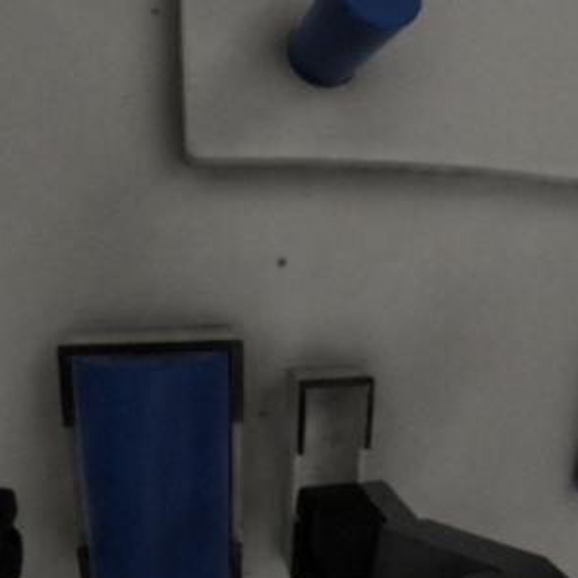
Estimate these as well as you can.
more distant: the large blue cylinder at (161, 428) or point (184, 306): Point (184, 306)
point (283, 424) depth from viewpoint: 13.6 cm
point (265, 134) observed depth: 11.5 cm
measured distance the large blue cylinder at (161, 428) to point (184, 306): 3.9 cm
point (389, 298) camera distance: 13.9 cm
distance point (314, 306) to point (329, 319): 0.5 cm
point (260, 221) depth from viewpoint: 13.0 cm
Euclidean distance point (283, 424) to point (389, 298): 4.2 cm
